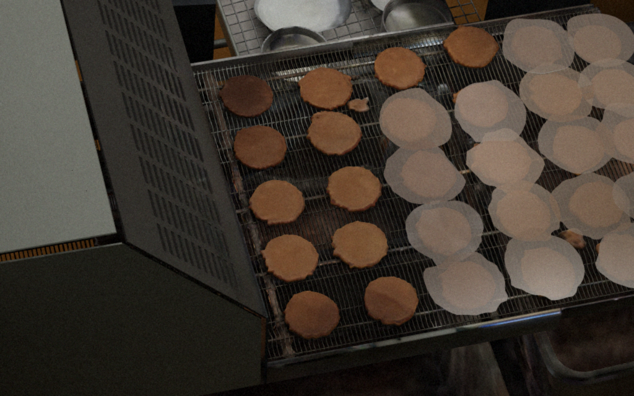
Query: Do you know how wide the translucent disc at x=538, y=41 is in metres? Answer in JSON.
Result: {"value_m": 0.13}
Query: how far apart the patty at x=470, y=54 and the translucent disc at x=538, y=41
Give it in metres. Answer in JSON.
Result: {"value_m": 0.13}
